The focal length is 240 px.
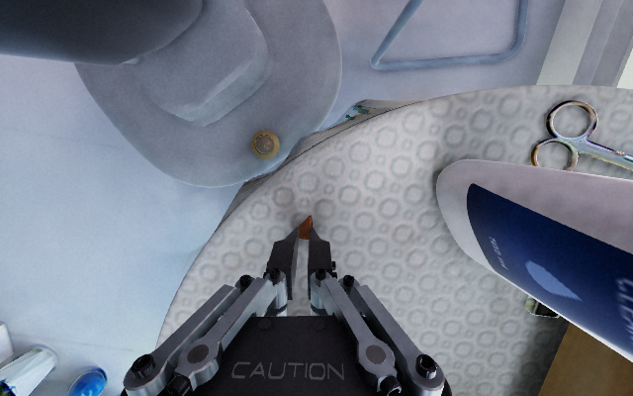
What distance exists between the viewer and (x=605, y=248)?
7.1 cm

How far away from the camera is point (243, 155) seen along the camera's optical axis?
1.760 ft

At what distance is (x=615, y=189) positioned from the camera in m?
0.078

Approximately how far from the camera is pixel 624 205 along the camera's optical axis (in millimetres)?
72

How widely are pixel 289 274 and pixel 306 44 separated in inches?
20.23

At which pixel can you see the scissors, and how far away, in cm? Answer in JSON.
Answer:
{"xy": [596, 151], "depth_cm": 16.3}

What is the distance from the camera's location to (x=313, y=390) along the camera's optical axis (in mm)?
66

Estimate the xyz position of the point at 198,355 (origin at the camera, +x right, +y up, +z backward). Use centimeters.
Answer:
(-3.4, -4.6, -6.9)

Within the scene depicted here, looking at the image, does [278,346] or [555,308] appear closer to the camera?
[278,346]

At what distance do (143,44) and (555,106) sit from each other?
0.370m

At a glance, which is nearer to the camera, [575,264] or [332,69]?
[575,264]

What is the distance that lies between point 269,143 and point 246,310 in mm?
460

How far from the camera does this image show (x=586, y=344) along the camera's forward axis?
164mm

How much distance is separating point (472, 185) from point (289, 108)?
1.480ft

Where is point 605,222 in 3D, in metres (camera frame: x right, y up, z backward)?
(0.088, -0.007, -0.073)

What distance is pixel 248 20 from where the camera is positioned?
16.32 inches

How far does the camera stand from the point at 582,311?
0.086 metres

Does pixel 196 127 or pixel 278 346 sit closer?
pixel 278 346
